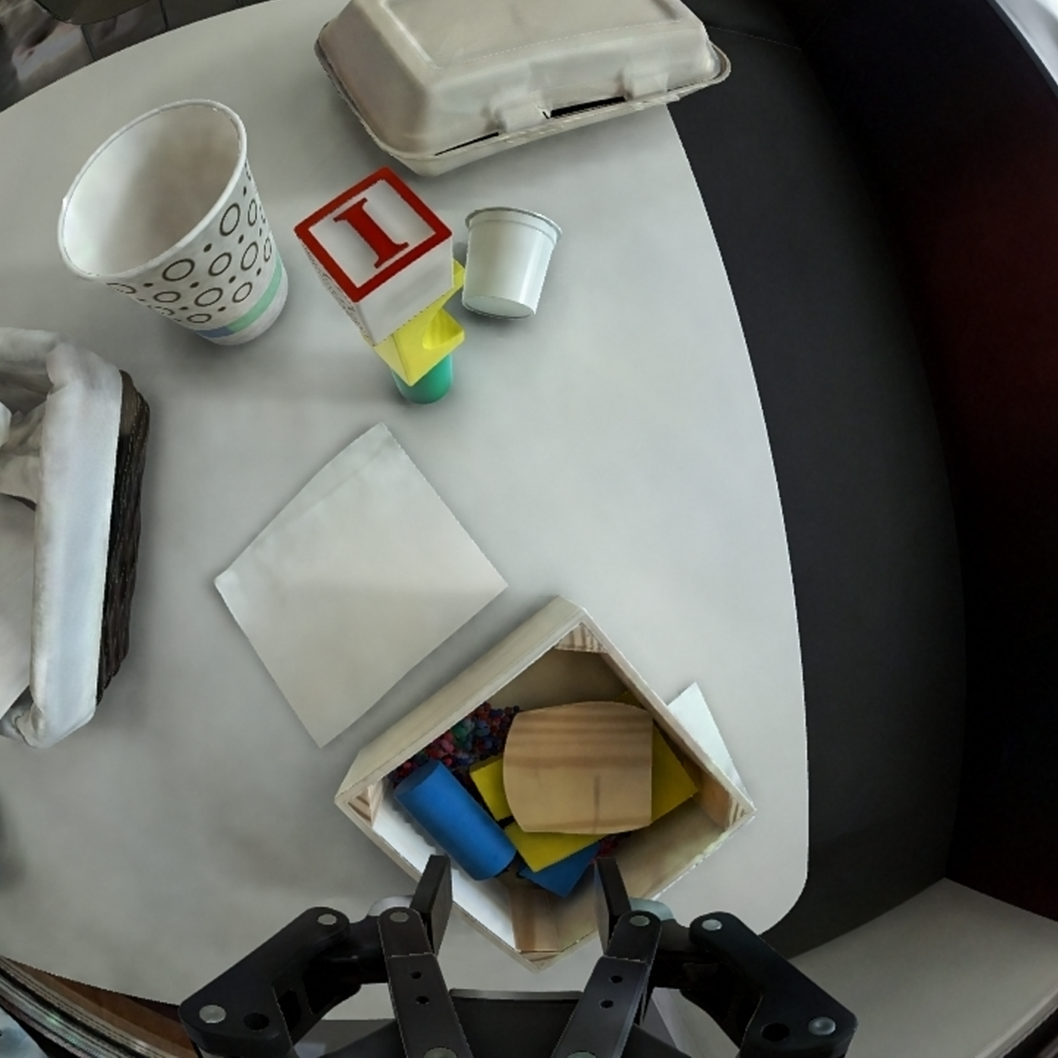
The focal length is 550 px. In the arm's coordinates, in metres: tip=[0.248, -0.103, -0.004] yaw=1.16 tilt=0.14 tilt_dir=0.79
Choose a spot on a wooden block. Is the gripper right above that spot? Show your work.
Wooden block: pixel (578, 768)
Going straight down, the gripper lands at: (506, 793)
Gap right in the image: about 0.033 m
Gap up in the image: about 0.012 m
Image right, in the arm's axes = (cos(yaw), sin(yaw)) = (cos(1.16), sin(1.16)) = (0.399, 0.917)
Image up, in the arm's axes = (-sin(yaw), cos(yaw)) = (-0.917, 0.399)
Move = gap right * image right + gap up * image up = 0.033 * (0.399, 0.917) + 0.012 * (-0.917, 0.399) = (0.002, 0.035) m
Target = tip + move = (0.248, -0.103) + (0.002, 0.035) = (0.250, -0.068) m
Length of the move = sqrt(0.002^2 + 0.035^2) = 0.035 m
Lined up (within 0.02 m)? 0.035 >= 0.02, so no
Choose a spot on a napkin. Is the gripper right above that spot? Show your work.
Napkin: pixel (335, 609)
Going straight down, the gripper lands at: (506, 793)
Gap right in the image: about -0.082 m
Gap up in the image: about 0.083 m
Image right, in the arm's axes = (cos(yaw), sin(yaw)) = (cos(1.16), sin(1.16)) = (0.399, 0.917)
Image up, in the arm's axes = (-sin(yaw), cos(yaw)) = (-0.917, 0.399)
Move = gap right * image right + gap up * image up = -0.082 * (0.399, 0.917) + 0.083 * (-0.917, 0.399) = (-0.109, -0.042) m
Target = tip + move = (0.248, -0.103) + (-0.109, -0.042) = (0.139, -0.145) m
Length of the move = sqrt((-0.109)^2 + (-0.042)^2) = 0.117 m
Lined up (within 0.02 m)? 0.117 >= 0.02, so no
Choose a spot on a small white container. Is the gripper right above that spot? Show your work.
Small white container: pixel (506, 279)
Going straight down, the gripper lands at: (506, 793)
Gap right in the image: about 0.000 m
Gap up in the image: about 0.239 m
Image right, in the arm's axes = (cos(yaw), sin(yaw)) = (cos(1.16), sin(1.16)) = (0.399, 0.917)
Image up, in the arm's axes = (-sin(yaw), cos(yaw)) = (-0.917, 0.399)
Move = gap right * image right + gap up * image up = 0.000 * (0.399, 0.917) + 0.239 * (-0.917, 0.399) = (-0.219, 0.095) m
Target = tip + move = (0.248, -0.103) + (-0.219, 0.095) = (0.029, -0.008) m
Length of the move = sqrt((-0.219)^2 + 0.095^2) = 0.239 m
Lined up (within 0.02 m)? 0.239 >= 0.02, so no
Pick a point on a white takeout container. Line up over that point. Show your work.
White takeout container: pixel (445, 90)
Going straight down, the gripper lands at: (506, 793)
Gap right in the image: about -0.035 m
Gap up in the image: about 0.328 m
Image right, in the arm's axes = (cos(yaw), sin(yaw)) = (cos(1.16), sin(1.16)) = (0.399, 0.917)
Image up, in the arm's axes = (-sin(yaw), cos(yaw)) = (-0.917, 0.399)
Move = gap right * image right + gap up * image up = -0.035 * (0.399, 0.917) + 0.328 * (-0.917, 0.399) = (-0.315, 0.099) m
Target = tip + move = (0.248, -0.103) + (-0.315, 0.099) = (-0.067, -0.004) m
Length of the move = sqrt((-0.315)^2 + 0.099^2) = 0.330 m
Lined up to begin with (within 0.02 m)? 0.330 >= 0.02, so no
